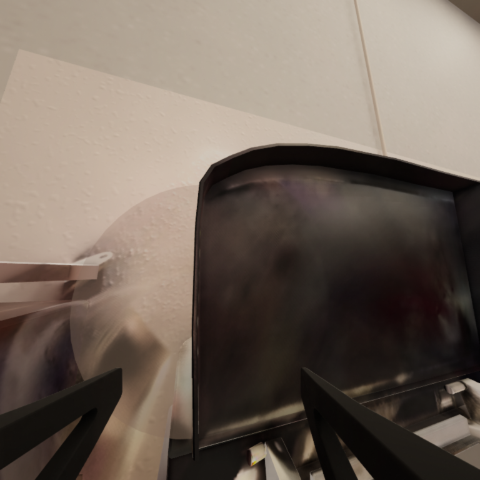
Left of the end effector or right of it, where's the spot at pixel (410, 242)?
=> Right
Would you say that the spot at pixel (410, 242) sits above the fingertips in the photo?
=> Yes
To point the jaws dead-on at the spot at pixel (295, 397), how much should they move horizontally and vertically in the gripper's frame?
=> 0.068 m to the right; 0.083 m down
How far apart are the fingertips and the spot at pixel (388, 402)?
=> 0.259 m
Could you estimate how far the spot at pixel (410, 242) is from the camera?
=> 0.239 m
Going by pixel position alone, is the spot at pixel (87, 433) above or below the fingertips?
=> Below
